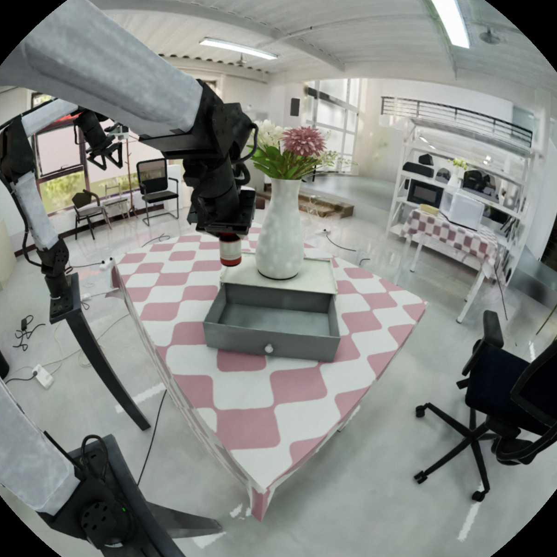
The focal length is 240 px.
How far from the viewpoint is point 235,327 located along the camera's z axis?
0.383 m

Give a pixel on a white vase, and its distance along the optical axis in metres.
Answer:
(283, 240), 0.455 metres

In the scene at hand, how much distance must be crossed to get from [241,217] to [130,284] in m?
0.426

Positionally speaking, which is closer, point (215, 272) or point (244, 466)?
point (244, 466)

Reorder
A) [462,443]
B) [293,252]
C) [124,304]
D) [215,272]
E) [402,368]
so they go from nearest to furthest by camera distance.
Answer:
[293,252], [215,272], [462,443], [402,368], [124,304]

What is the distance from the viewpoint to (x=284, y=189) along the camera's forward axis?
420mm

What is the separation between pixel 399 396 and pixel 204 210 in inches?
53.50

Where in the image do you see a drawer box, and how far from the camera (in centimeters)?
(245, 311), 50.8 centimeters

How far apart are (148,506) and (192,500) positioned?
0.797 m

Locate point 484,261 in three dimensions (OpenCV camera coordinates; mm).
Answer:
(1607, -137, 1400)

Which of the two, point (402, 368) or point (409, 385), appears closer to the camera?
point (409, 385)

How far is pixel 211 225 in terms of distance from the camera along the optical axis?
1.145 ft

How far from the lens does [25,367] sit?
35.91 inches

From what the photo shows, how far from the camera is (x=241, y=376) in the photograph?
37.1 centimetres

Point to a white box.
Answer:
[453,208]

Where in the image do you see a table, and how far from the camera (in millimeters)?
[474, 243], 1442 millimeters

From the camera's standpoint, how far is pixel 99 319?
1457 millimetres

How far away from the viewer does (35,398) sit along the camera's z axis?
77.7 cm

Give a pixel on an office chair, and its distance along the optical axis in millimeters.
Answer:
(518, 400), 439 millimeters

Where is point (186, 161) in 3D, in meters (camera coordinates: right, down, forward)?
(-0.108, -0.138, 0.246)

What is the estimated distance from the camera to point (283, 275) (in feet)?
1.622

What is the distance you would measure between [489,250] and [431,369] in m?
1.019
